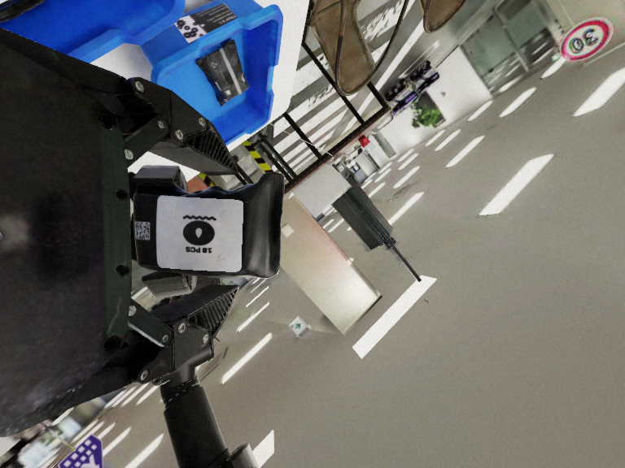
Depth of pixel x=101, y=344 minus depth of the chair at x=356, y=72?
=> -126.1 cm
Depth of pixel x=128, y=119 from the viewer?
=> 9.6 cm
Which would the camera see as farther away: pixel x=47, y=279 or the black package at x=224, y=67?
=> the black package at x=224, y=67
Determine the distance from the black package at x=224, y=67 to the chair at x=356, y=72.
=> 119.8 cm
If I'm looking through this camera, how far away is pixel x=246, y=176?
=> 135.9 cm
